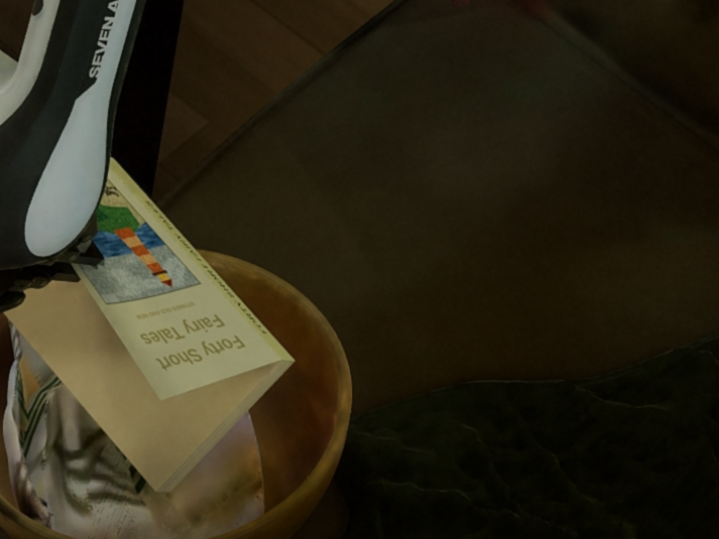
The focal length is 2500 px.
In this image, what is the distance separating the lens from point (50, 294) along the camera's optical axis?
5.580 feet

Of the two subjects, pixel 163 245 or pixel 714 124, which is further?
pixel 714 124

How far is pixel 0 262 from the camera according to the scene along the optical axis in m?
1.265

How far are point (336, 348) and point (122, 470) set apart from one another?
0.582 feet

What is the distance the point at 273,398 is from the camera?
1.883 meters

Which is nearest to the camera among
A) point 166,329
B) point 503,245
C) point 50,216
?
point 50,216

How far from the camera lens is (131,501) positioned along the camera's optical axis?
5.797ft

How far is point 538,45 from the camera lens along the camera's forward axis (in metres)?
2.222

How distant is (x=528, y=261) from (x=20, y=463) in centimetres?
52.8

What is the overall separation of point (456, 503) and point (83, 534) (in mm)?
294

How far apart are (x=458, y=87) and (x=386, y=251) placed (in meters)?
0.195

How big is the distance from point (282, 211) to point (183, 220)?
0.278 feet

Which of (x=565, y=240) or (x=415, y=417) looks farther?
(x=565, y=240)

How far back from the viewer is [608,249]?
2104mm

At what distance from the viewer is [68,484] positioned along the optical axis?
5.797 feet

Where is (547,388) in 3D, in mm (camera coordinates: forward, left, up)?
(1989, -149, -95)

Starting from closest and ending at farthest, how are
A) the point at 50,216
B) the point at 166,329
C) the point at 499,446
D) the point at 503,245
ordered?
the point at 50,216 → the point at 166,329 → the point at 499,446 → the point at 503,245

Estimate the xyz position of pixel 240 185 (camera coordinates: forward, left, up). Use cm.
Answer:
(207.8, 9.9, 7.0)

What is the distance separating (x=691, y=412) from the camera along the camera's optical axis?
77.35 inches

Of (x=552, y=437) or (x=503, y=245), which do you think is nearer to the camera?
(x=552, y=437)

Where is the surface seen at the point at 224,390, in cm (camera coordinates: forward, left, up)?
(164.8, 8.9, -8.0)

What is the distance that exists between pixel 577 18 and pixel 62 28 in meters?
1.054

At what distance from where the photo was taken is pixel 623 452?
1.947m
